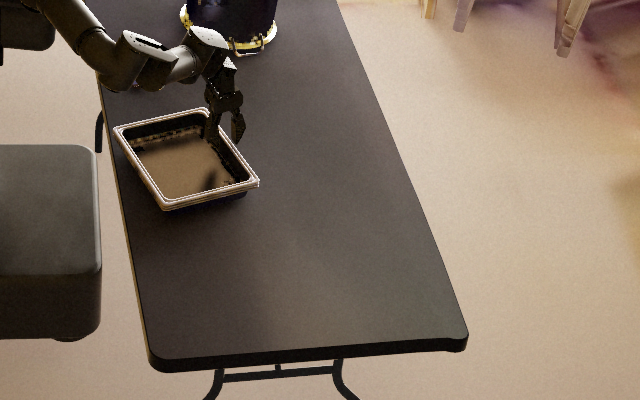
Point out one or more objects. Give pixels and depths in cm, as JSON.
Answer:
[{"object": "metal pan", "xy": [162, 141], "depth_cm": 388.3}]

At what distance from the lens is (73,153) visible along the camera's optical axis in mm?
4408

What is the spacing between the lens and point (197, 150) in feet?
12.701

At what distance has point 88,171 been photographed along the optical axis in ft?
14.283

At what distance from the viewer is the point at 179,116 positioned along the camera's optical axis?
3.890 meters

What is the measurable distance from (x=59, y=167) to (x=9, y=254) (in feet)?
1.273

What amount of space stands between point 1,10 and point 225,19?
714mm

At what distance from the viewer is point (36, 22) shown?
3.716 m

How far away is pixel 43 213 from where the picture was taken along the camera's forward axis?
419.6 centimetres

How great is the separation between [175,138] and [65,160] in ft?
1.977

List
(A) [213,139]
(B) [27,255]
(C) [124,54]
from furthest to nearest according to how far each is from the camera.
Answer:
(B) [27,255], (A) [213,139], (C) [124,54]

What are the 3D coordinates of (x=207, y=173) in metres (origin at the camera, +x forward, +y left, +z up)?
(3.806, 0.280, 0.066)

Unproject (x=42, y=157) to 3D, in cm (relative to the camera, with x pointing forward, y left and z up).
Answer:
(437.8, 79.4, 12.2)

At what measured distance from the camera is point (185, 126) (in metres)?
3.917

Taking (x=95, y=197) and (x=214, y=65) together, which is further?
(x=95, y=197)

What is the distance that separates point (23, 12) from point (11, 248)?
2.307ft

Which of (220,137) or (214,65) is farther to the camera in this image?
(220,137)

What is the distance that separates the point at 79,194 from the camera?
4.273 metres
